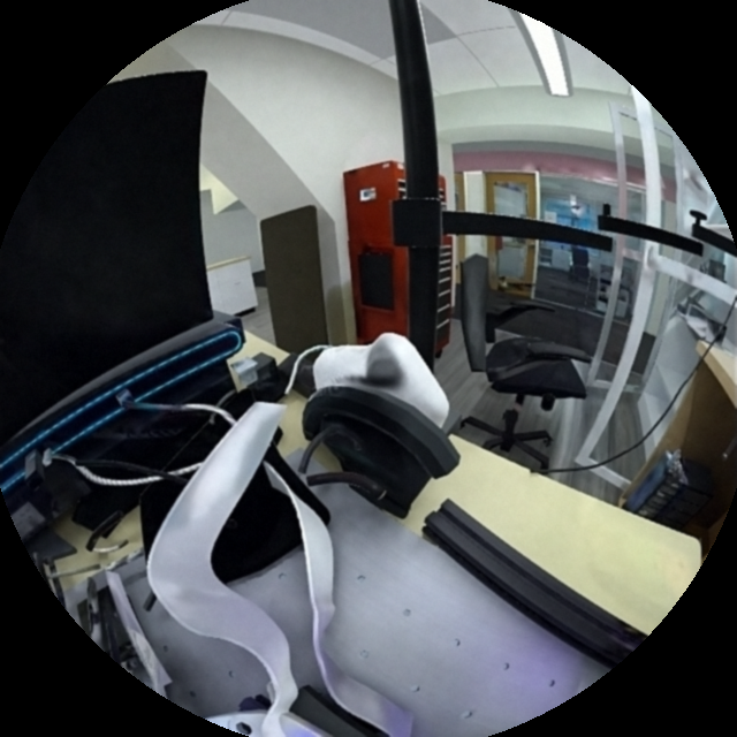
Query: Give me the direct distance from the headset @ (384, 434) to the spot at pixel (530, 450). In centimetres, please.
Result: 129.8 centimeters
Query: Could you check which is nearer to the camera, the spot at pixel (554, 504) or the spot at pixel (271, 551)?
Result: The spot at pixel (271, 551)
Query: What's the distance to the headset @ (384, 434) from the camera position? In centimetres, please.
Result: 15.8 centimeters
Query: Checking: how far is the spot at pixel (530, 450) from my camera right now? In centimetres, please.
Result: 111.5 centimeters
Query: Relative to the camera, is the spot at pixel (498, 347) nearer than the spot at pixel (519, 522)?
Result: No
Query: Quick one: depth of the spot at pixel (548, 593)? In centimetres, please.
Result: 9.8 centimeters
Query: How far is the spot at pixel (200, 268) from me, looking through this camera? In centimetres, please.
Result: 19.7 centimeters
